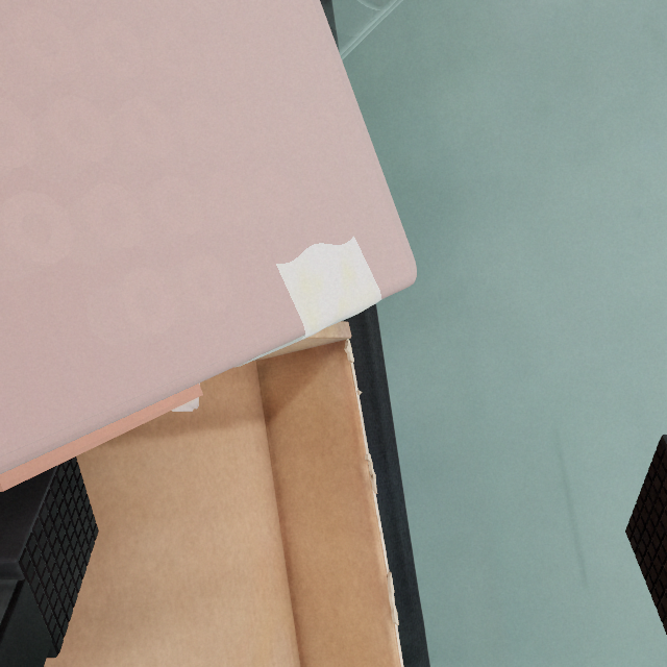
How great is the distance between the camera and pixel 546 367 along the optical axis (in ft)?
1.854

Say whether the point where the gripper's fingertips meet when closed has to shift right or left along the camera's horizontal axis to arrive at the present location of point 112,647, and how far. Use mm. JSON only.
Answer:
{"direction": "left", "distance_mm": 62}

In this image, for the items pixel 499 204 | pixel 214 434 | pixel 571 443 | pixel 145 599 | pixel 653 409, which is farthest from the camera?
pixel 499 204

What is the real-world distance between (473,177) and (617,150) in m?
0.117

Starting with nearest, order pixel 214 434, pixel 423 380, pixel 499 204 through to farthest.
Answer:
pixel 214 434 → pixel 499 204 → pixel 423 380

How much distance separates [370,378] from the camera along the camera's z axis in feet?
1.034

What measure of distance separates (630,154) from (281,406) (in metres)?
0.400

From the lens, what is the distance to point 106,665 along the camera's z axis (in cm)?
18.8

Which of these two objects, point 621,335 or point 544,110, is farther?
point 544,110

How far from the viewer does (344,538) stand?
236 mm

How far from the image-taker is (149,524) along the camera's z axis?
8.14 inches

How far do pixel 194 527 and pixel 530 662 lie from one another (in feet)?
1.457

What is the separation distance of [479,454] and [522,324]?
11.3 cm

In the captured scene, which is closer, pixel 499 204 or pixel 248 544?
pixel 248 544

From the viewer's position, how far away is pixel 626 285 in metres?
0.531

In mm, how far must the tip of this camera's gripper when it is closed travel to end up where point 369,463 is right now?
143

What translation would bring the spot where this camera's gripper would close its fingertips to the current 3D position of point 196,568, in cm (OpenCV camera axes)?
(-4.5, 5.0, 12.7)

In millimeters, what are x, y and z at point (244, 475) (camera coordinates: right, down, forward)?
(-30, 47, 241)

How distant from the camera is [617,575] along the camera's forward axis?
1.732ft

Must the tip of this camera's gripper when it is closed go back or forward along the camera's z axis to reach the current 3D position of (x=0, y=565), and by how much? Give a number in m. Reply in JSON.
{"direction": "back", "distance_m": 0.018}

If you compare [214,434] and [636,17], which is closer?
[214,434]

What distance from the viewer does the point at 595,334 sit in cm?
54.3

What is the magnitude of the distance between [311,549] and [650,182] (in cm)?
40.9

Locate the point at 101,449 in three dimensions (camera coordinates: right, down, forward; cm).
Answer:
(-6.4, 3.2, 19.9)

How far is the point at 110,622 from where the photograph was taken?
0.626ft

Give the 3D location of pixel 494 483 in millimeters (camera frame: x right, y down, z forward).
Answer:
(131, 122, 588)

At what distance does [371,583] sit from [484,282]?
0.404 metres
